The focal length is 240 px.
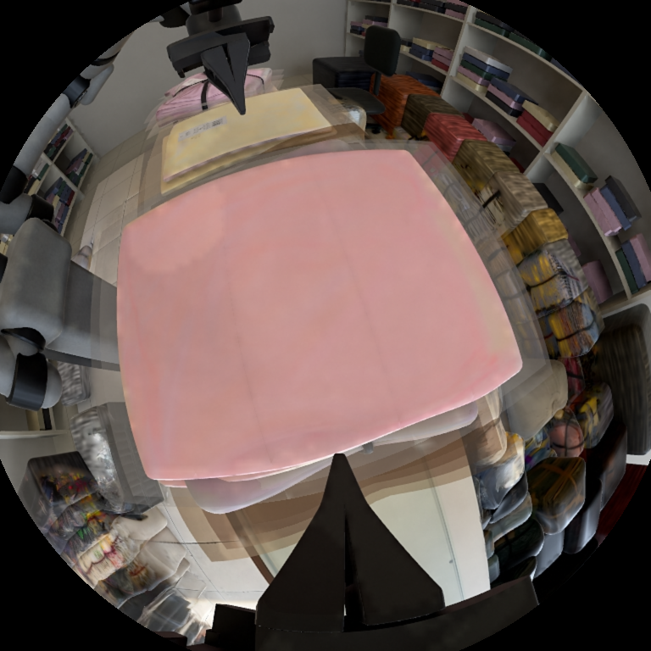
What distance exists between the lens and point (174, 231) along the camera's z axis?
0.16 m

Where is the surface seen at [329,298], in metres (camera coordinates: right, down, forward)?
(0.002, -0.016, 0.149)

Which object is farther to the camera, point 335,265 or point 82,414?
point 82,414

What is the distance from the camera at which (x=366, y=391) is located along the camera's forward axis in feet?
0.45

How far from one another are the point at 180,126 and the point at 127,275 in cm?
41.8

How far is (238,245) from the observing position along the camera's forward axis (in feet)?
0.52

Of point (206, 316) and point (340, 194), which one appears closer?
point (206, 316)

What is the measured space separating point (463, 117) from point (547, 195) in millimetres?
736

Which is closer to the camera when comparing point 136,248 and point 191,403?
point 191,403

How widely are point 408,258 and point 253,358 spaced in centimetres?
12.2

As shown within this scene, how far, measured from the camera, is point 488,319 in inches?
5.94

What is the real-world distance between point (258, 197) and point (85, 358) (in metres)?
0.63

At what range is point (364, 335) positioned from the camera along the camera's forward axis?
0.14 meters

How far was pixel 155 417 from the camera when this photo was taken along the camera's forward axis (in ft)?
0.43

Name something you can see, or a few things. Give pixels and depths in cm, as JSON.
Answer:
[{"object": "pink wrapped garment", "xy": [369, 252], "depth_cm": 15.8}]

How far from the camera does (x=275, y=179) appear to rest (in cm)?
17.3

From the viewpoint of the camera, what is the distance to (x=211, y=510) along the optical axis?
126 millimetres

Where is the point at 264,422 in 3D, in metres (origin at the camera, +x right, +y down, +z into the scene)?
(-0.036, 0.057, 0.131)
